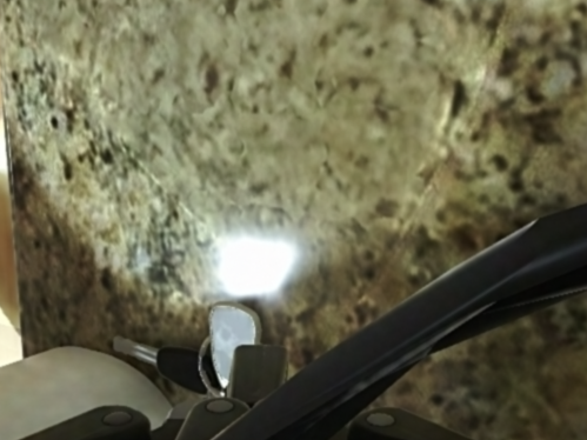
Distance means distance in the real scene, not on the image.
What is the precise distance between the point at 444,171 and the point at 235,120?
85 mm

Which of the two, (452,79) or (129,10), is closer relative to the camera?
(452,79)

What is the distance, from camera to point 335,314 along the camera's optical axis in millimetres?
291

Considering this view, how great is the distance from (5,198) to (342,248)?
12.97 inches

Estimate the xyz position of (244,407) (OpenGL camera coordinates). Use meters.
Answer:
(-0.009, -0.036, -0.158)

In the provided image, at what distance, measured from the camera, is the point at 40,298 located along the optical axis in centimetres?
39.2

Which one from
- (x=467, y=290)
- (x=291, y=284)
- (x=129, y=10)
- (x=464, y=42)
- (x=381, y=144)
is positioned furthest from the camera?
(x=129, y=10)

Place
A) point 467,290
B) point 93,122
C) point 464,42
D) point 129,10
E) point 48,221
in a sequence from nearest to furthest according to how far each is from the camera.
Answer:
point 467,290, point 464,42, point 129,10, point 93,122, point 48,221

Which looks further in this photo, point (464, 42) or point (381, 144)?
point (381, 144)

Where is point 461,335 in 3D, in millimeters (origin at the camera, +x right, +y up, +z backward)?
(16, -11, -79)

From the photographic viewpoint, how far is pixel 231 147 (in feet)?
1.008

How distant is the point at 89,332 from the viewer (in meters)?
0.374

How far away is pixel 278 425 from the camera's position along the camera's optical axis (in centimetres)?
7.4

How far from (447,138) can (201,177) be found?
0.342 feet

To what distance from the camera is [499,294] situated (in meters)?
0.070

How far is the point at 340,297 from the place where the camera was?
28.9cm

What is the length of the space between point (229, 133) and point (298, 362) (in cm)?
8.8

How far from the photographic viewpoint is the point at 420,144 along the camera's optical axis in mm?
261

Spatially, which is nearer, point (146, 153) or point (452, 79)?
point (452, 79)

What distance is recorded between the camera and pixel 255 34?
0.292 metres

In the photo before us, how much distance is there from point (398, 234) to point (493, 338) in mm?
44

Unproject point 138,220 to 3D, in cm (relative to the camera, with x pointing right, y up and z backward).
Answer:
(-6.4, 0.0, -34.4)
